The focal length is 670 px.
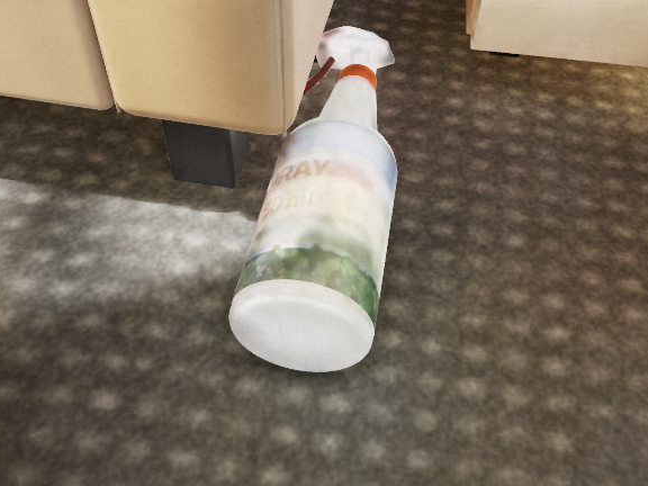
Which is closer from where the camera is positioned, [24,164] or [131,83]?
[131,83]

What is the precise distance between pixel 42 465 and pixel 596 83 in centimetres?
54.9

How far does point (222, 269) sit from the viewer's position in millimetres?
470

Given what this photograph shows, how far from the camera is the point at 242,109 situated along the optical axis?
0.370m

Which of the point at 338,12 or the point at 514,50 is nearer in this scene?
the point at 514,50

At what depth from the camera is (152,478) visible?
377mm

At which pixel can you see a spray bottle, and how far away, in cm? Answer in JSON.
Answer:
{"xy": [316, 269], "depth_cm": 36.7}

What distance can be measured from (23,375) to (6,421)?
3.0 cm

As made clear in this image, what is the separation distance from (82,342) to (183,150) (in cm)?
15.5

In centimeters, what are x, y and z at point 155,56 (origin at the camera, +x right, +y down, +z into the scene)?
(-8.8, -9.7, 35.4)

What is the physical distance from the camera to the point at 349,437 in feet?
1.293

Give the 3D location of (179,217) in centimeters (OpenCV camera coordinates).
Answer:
(-10.7, -1.9, 49.9)

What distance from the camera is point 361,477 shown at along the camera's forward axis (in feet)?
1.243

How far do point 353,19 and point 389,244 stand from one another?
292 millimetres

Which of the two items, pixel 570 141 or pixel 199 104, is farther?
pixel 570 141

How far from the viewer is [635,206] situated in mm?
519

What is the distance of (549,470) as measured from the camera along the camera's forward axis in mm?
383

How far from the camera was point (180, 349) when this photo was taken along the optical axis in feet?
1.407
